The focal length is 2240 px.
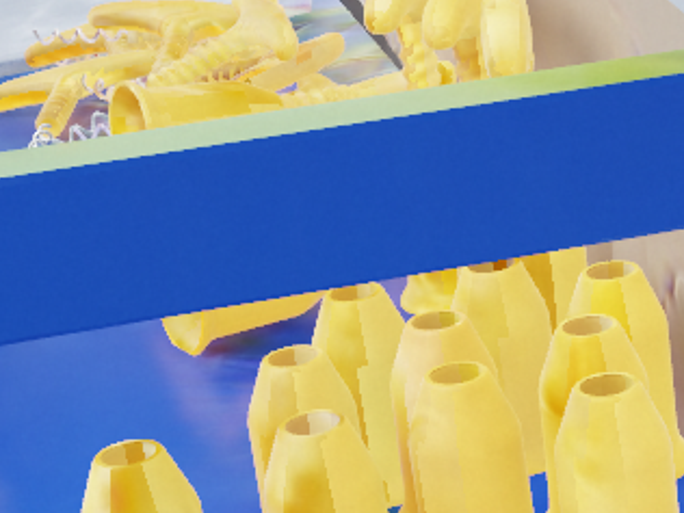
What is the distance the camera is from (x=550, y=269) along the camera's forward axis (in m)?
0.616

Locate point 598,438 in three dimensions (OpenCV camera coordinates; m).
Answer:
(0.056, 0.040, 0.487)

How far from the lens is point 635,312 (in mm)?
552

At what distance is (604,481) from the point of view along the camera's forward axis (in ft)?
1.599

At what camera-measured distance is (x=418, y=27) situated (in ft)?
2.217

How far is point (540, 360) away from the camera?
578mm

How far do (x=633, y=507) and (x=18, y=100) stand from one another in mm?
561

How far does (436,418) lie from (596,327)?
0.052 meters

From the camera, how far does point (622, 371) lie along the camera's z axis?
52.2 cm

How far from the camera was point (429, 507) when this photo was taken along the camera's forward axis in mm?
513

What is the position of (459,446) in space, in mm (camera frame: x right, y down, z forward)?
(26, 43, 504)

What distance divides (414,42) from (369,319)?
0.136 meters

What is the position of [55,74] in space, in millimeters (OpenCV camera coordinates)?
(-122, -78, 989)

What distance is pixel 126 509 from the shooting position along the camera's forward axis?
48.9cm

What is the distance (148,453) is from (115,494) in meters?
0.016

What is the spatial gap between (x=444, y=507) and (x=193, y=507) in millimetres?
57

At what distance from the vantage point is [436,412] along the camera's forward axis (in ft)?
1.659

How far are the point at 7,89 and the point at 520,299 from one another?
472 mm
